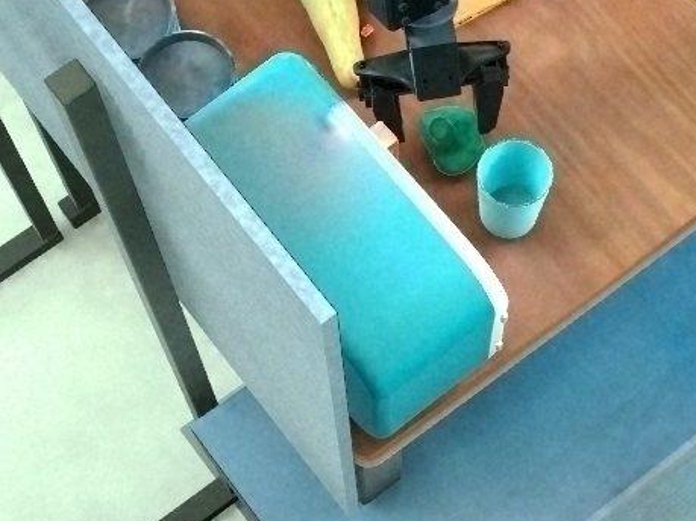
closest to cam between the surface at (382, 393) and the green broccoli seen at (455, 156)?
surface at (382, 393)
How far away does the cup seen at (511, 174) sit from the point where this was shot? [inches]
44.8
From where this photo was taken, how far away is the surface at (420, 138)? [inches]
46.2
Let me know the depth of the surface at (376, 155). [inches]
39.3
